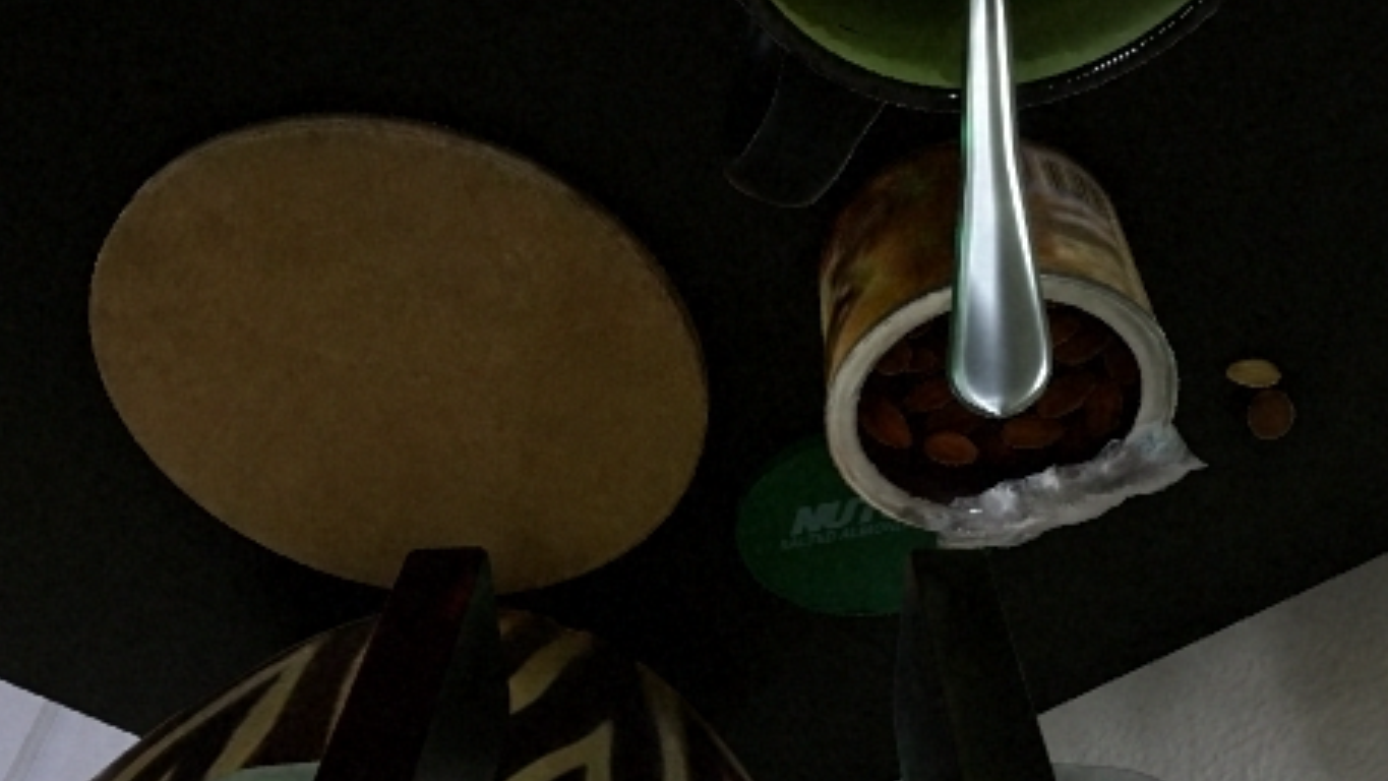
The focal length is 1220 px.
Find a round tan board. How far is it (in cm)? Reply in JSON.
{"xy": [529, 358], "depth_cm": 35.9}
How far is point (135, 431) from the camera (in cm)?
38.4
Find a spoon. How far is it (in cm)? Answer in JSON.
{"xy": [996, 236], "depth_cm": 18.2}
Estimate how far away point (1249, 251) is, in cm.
33.7
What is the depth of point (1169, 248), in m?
0.337
